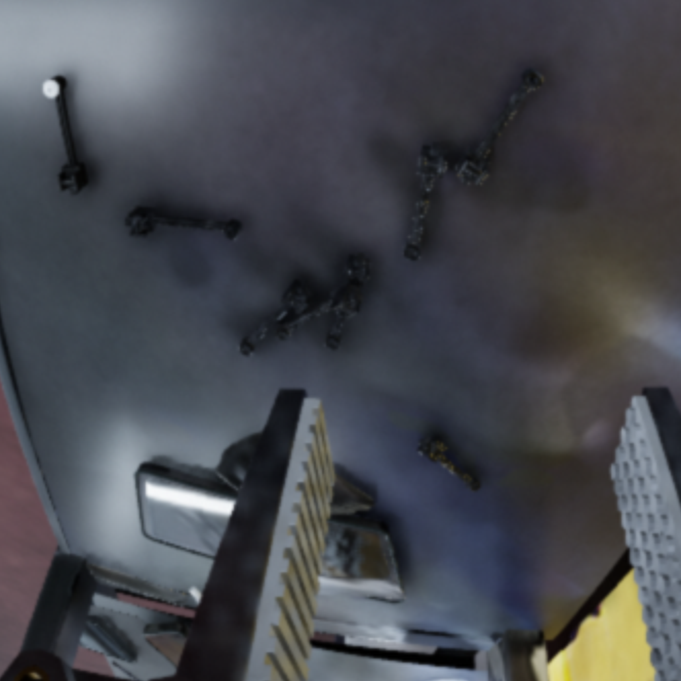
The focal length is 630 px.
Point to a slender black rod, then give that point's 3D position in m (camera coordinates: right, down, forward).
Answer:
(52,89), at (-0.114, -0.095, 0.214)

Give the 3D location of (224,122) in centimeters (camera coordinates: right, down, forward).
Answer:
(-4.6, -8.2, 22.8)

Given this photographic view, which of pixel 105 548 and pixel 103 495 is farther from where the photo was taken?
pixel 105 548

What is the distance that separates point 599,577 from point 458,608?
0.368ft

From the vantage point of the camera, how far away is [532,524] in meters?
0.371

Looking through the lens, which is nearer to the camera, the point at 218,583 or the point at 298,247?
the point at 218,583

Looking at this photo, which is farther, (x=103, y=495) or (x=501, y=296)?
(x=103, y=495)

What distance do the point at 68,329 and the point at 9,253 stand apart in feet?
0.164

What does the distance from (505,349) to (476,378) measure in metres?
0.022

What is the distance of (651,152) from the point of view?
21.3cm

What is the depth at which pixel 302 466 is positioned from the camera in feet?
0.330

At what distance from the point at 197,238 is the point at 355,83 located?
9.6 centimetres

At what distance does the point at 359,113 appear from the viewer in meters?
0.221

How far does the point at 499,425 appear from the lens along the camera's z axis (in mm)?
316

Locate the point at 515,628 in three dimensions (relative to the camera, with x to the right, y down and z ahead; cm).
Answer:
(14.0, 24.2, 47.2)

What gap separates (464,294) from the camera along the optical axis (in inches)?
10.49

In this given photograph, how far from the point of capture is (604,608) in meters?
0.447

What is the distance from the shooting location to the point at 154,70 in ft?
0.712
